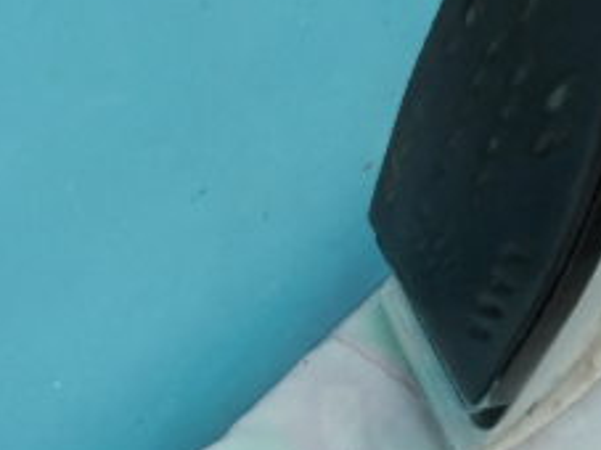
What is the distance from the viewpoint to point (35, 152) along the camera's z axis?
0.218m

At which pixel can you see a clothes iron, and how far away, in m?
(575, 205), 0.166 m

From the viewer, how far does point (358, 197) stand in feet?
1.226

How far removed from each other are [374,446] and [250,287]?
4.21 inches

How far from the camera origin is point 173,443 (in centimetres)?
33.9

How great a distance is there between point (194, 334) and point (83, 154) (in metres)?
0.117

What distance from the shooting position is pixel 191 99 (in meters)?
0.254

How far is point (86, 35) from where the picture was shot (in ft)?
0.706

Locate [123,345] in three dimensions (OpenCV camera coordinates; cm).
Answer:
(-7.6, 5.6, 28.1)

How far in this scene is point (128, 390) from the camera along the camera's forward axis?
11.62 inches

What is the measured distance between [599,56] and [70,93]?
0.164 metres

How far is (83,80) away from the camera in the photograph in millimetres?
220

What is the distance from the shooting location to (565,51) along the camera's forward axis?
0.171 m

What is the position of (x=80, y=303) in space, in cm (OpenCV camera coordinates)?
(-8.3, 3.3, 25.5)

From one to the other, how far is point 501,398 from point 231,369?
0.170 m
